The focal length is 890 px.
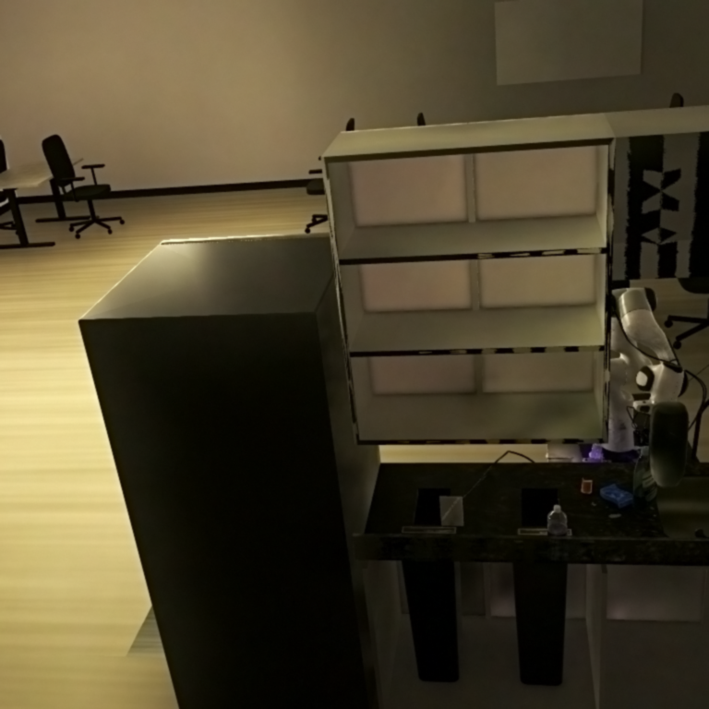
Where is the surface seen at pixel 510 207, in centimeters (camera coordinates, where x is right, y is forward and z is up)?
(48.7, 275.4, 45.8)

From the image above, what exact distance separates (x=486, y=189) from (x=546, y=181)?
18.5cm

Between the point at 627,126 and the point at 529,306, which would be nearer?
the point at 627,126

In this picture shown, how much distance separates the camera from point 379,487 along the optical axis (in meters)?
3.446

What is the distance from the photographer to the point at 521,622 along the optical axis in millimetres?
3324

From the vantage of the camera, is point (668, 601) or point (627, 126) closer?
point (627, 126)

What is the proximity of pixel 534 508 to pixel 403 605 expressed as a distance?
31.55 inches

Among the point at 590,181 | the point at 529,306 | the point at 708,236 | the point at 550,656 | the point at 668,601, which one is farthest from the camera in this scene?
the point at 668,601

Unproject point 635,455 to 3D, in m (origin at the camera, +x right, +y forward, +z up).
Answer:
(1.160, 3.654, -0.417)

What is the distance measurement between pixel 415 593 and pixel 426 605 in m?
0.069

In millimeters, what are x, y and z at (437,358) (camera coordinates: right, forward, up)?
(282, 3023, -14)

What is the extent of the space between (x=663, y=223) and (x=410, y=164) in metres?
0.794

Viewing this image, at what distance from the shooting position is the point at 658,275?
8.068 ft

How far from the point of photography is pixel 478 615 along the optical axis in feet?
12.605

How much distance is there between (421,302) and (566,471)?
98.7 cm

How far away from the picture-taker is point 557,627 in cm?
330.5

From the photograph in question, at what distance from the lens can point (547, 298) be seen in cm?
286.7

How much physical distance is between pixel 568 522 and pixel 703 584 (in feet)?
2.869

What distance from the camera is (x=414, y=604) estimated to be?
335.6cm

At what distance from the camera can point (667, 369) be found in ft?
9.633

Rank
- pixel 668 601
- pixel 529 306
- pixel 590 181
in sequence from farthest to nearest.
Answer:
pixel 668 601 > pixel 529 306 > pixel 590 181

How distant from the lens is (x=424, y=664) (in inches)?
137.55

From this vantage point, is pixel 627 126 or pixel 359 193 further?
pixel 359 193
